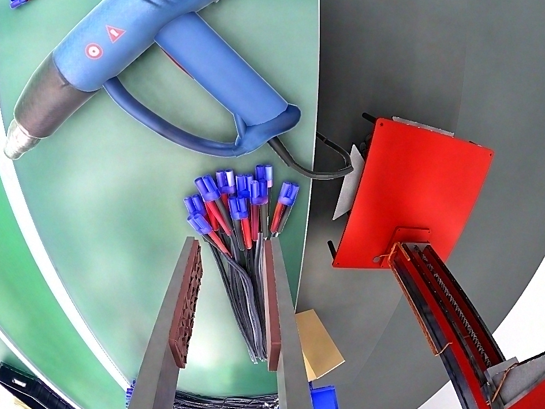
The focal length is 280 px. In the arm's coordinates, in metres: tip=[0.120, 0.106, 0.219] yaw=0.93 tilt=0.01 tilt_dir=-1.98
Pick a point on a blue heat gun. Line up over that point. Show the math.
Blue heat gun: pixel (54, 100)
Going straight down, the gripper lands at: (242, 147)
Error right in the picture: about -0.151 m
Error up in the picture: about 0.070 m
Picture right, in the arm's axes = (cos(yaw), sin(yaw)) = (cos(0.93), sin(0.93)) = (0.598, 0.802)
Picture up, in the arm's axes = (-sin(yaw), cos(yaw)) = (-0.802, 0.598)
Move = error right * picture right + error up * picture up = -0.151 * (0.598, 0.802) + 0.070 * (-0.802, 0.598) = (-0.146, -0.079) m
Goal = tip + move = (0.120, 0.106) + (-0.146, -0.079) = (-0.026, 0.027) m
Length of the move = sqrt((-0.146)^2 + (-0.079)^2) = 0.166 m
Lined up already (within 0.02 m)? 0.166 >= 0.02, so no
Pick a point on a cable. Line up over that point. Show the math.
Cable: pixel (236, 298)
Going straight down, the gripper lands at: (242, 147)
Error right in the picture: about -0.011 m
Error up in the picture: about -0.211 m
Picture right, in the arm's axes = (cos(yaw), sin(yaw)) = (cos(0.93), sin(0.93)) = (0.598, 0.802)
Picture up, in the arm's axes = (-sin(yaw), cos(yaw)) = (-0.802, 0.598)
Move = error right * picture right + error up * picture up = -0.011 * (0.598, 0.802) + (-0.211) * (-0.802, 0.598) = (0.163, -0.135) m
Goal = tip + move = (0.120, 0.106) + (0.163, -0.135) = (0.283, -0.029) m
Length of the move = sqrt(0.163^2 + (-0.135)^2) = 0.212 m
Lined up already (within 0.02 m)? 0.212 >= 0.02, so no
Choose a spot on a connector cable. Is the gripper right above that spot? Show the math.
Connector cable: pixel (194, 220)
Going straight down, the gripper lands at: (242, 147)
Error right in the picture: about -0.051 m
Error up in the picture: about -0.073 m
Picture right, in the arm's axes = (cos(yaw), sin(yaw)) = (cos(0.93), sin(0.93)) = (0.598, 0.802)
Picture up, in the arm's axes = (-sin(yaw), cos(yaw)) = (-0.802, 0.598)
Move = error right * picture right + error up * picture up = -0.051 * (0.598, 0.802) + (-0.073) * (-0.802, 0.598) = (0.028, -0.085) m
Goal = tip + move = (0.120, 0.106) + (0.028, -0.085) = (0.148, 0.021) m
Length of the move = sqrt(0.028^2 + (-0.085)^2) = 0.089 m
Lined up (within 0.02 m)? 0.089 >= 0.02, so no
